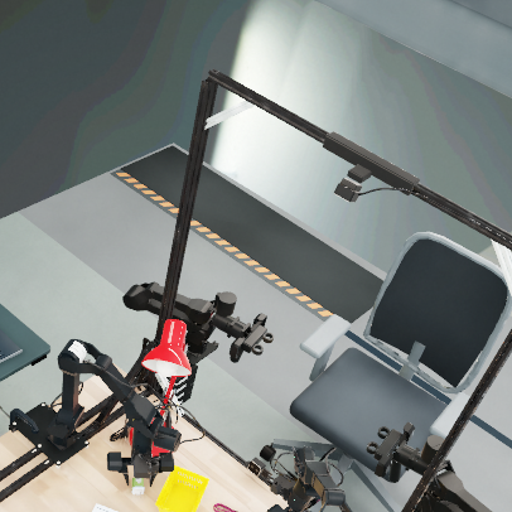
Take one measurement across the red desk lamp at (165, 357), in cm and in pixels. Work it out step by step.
Actual size ≈ 12.3 cm
Opposite edges: (152, 349), (191, 372)
Size in pixels = √((191 - 152)² + (372 - 349)²) = 45 px
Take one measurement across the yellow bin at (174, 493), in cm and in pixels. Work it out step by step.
Actual size ≈ 11.4 cm
Opposite edges: (163, 486), (200, 502)
Size in pixels = √((200 - 163)² + (502 - 486)²) = 40 px
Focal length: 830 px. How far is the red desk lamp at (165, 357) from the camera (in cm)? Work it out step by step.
Depth = focal length · actual size / size in pixels = 830 · 12.3 / 45 = 226.9 cm
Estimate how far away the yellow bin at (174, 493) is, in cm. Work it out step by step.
Depth = focal length · actual size / size in pixels = 830 · 11.4 / 40 = 236.6 cm
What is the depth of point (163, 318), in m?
2.404
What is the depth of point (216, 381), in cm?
384.5
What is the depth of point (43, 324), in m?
3.939
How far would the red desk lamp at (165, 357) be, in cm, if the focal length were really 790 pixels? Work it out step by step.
Depth = focal length · actual size / size in pixels = 790 · 12.3 / 45 = 215.9 cm
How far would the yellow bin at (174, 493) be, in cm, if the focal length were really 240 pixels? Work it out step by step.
Depth = focal length · actual size / size in pixels = 240 · 11.4 / 40 = 68.4 cm
